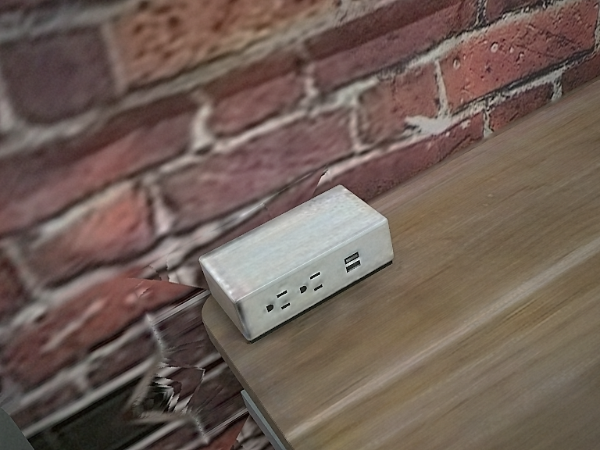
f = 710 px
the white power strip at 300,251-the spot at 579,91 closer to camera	white power strip at 300,251
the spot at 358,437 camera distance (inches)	18.4
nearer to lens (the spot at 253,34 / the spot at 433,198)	spot at 253,34
